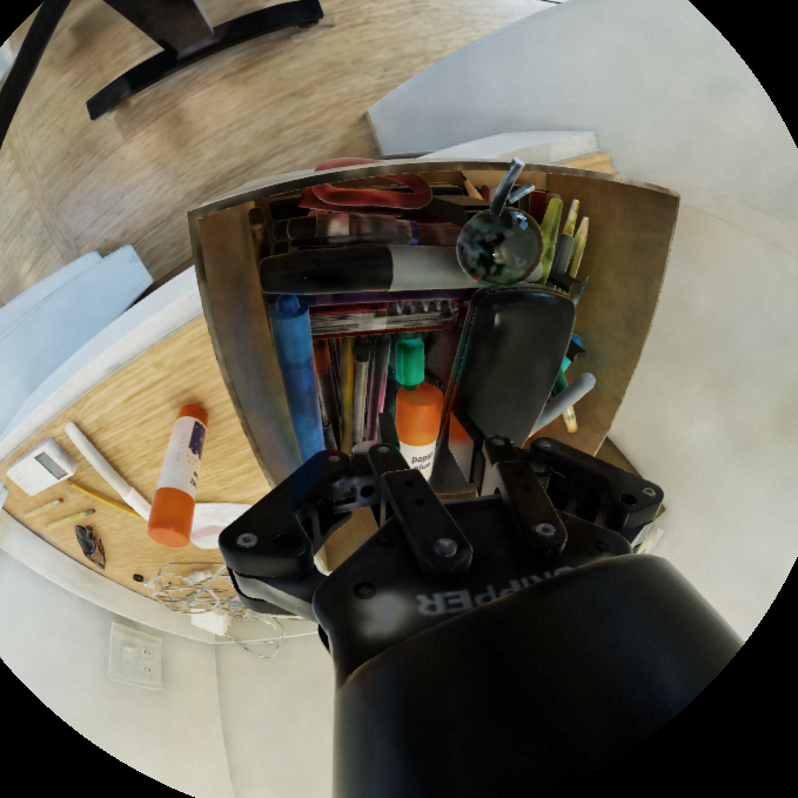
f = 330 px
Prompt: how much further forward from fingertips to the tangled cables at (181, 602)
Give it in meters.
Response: 0.091 m or so.

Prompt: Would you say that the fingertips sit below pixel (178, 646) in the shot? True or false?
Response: False.

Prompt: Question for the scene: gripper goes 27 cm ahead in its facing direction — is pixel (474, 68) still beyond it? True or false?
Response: false

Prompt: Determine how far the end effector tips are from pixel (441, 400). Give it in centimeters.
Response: 2.0 cm, roughly.

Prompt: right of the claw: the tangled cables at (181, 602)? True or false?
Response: false

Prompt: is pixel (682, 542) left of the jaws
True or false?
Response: false

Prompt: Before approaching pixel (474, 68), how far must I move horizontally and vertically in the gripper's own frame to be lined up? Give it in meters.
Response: Go 0.101 m right and 0.340 m up.

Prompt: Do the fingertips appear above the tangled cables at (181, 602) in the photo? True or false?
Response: True.

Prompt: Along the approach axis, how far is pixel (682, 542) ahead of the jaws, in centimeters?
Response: Around 1.5 cm forward.

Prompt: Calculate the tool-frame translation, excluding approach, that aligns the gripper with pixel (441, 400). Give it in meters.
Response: It's 0.013 m right and 0.011 m up in the gripper's frame.

